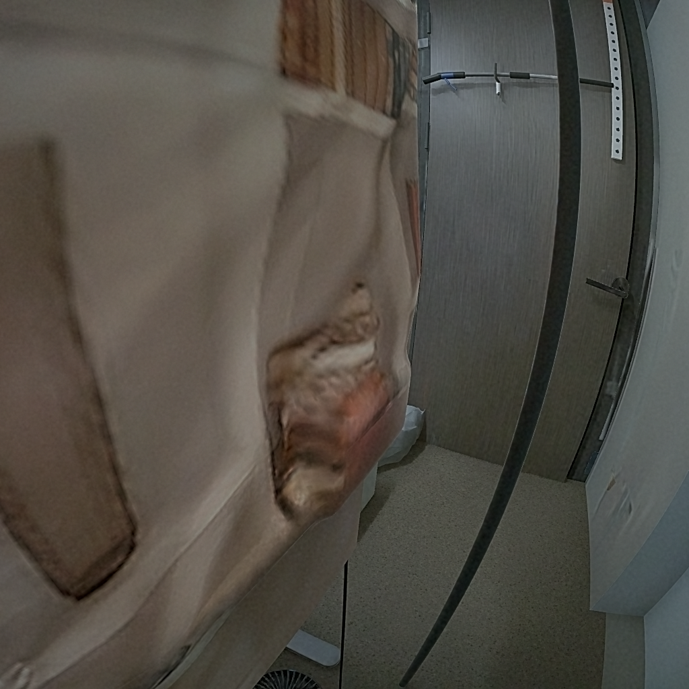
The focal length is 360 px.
Query: Tell me how far it is between point (268, 332) and point (516, 670).
A) 80.8 centimeters
B) 116.5 centimeters
C) 56.1 centimeters
D) 39.0 centimeters
Result: B)
Query: Work out how far point (428, 647) is from the camera's viewpoint.
A) 51.5 centimeters
B) 83.7 centimeters
C) 136.0 centimeters
Result: A)
Query: How far back from the lens is point (516, 670)?
A) 62.4 centimeters
B) 23.8 centimeters
C) 38.6 centimeters
D) 14.7 centimeters
Result: A)
Query: If you stretched a string from point (279, 258) straight to point (428, 647), how long would it be?
A) 76.1 centimeters
B) 45.9 centimeters
C) 126.3 centimeters
Result: A)
